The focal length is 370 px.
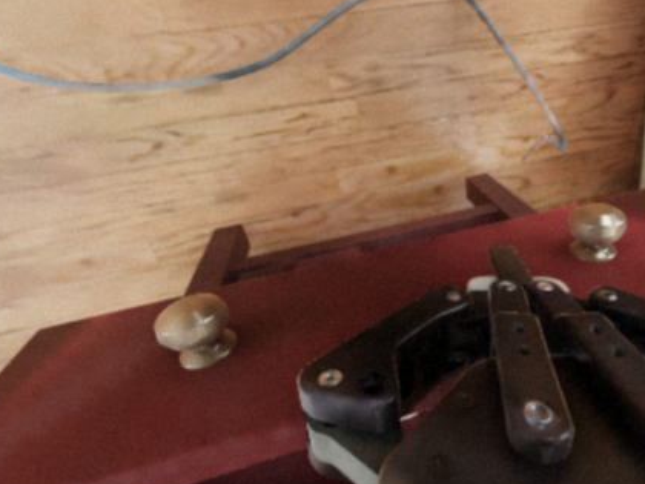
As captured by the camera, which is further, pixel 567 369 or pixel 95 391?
pixel 95 391

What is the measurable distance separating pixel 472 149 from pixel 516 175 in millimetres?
108

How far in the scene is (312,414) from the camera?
8.6cm

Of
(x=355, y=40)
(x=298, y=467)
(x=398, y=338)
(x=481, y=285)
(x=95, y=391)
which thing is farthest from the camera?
(x=355, y=40)

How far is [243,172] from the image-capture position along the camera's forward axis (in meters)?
0.622

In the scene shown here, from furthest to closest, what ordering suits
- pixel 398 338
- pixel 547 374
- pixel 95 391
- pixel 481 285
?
pixel 95 391 > pixel 481 285 > pixel 398 338 > pixel 547 374

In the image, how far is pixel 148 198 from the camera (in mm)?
642

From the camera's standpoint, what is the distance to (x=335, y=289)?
0.193 metres

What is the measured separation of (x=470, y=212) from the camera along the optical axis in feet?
1.659

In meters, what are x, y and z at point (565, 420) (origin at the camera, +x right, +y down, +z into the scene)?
(0.044, 0.033, 0.058)

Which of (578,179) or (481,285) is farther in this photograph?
(578,179)

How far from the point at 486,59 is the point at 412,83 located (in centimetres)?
12.3

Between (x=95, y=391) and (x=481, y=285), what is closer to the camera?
(x=481, y=285)

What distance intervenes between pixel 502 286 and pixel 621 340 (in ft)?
0.132

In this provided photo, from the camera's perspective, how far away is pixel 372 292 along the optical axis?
0.599ft

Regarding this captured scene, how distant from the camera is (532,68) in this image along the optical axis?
536 millimetres

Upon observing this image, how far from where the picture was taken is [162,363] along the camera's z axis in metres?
0.182

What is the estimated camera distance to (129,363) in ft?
0.617

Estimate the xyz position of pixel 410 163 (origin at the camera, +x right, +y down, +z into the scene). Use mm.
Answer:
(159, -133, 613)

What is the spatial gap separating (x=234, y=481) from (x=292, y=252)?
287mm

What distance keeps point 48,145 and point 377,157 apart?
1.410 feet

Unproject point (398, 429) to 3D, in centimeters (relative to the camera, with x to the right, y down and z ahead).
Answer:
(1.8, 4.1, 8.0)

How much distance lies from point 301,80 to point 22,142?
1.175ft
